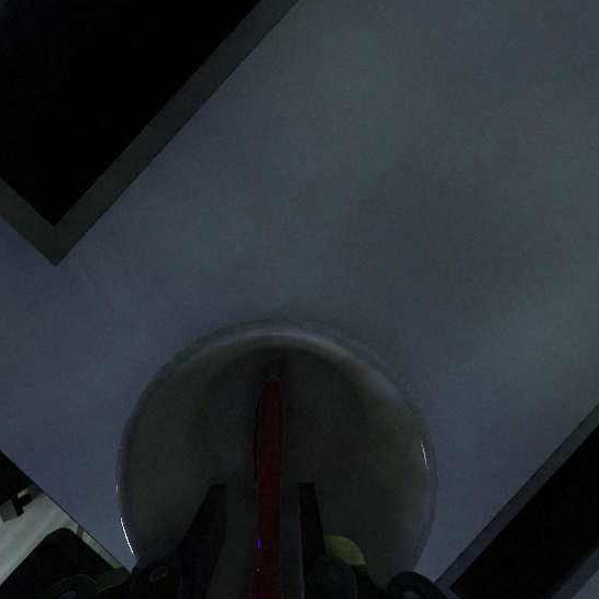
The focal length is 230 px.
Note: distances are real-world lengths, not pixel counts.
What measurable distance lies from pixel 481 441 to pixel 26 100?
0.44 metres

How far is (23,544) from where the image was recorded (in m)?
0.89

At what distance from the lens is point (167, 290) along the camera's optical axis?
0.496ft

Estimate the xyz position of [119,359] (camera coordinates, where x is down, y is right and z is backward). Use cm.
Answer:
(4.2, -12.2, -14.7)

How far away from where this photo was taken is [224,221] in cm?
15.6

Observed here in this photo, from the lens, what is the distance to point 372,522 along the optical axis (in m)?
0.11

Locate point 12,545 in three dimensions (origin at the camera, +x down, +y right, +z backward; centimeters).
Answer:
(108.6, -126.2, -88.5)

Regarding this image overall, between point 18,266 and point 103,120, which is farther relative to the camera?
point 103,120

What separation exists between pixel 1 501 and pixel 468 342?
0.69 m

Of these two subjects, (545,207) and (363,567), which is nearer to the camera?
(363,567)

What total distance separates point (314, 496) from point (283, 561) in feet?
0.17

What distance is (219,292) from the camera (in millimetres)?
153

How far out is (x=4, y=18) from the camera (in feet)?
0.53

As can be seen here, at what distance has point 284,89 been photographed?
6.45 inches

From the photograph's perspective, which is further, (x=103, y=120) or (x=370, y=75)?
(x=103, y=120)

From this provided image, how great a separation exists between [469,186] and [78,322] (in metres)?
0.28

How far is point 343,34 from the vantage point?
0.17 metres
